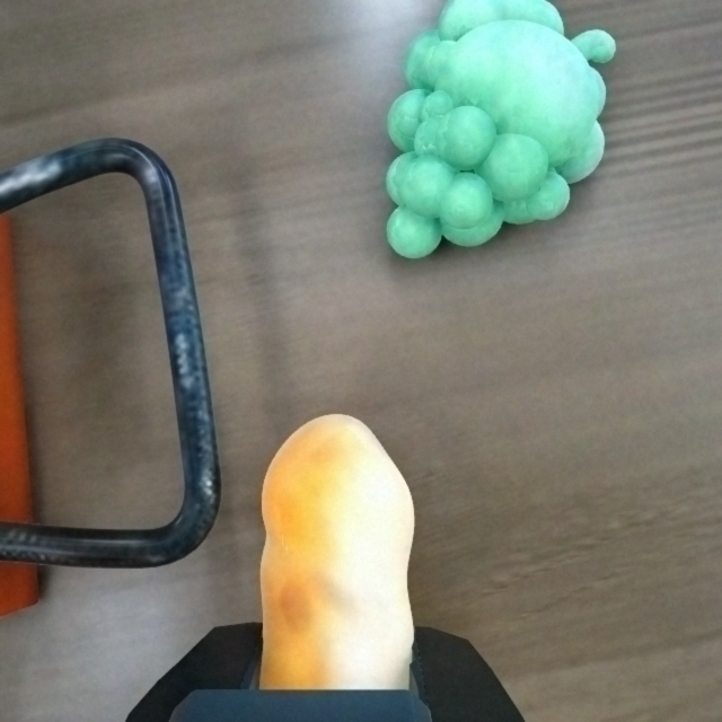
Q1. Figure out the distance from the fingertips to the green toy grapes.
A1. 14cm.

